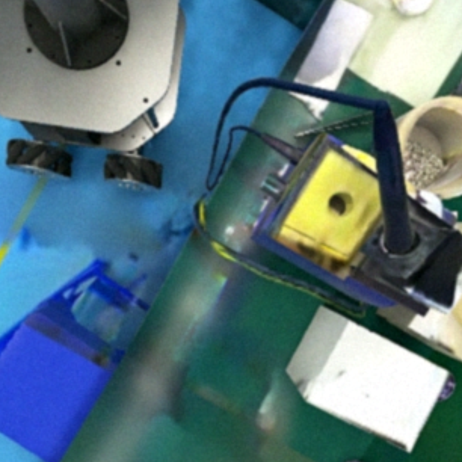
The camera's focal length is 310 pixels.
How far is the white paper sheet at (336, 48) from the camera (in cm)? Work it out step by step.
Physical size ≈ 4.4 cm
Edges: (315, 38), (350, 56)
Size in pixels = √((350 - 315)² + (56 - 38)²) = 39 px
Distance from the camera = focal length · physical size / size in pixels = 310 · 4.4 / 39 = 35.0 cm
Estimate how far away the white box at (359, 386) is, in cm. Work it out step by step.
Physical size ≈ 9.3 cm
Edges: (343, 419), (385, 338)
Size in pixels = √((385 - 343)² + (419 - 338)²) = 91 px
Distance from the camera = focal length · physical size / size in pixels = 310 · 9.3 / 91 = 31.7 cm
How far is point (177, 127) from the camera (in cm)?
107.2
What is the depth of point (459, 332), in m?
0.319
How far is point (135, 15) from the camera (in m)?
0.742
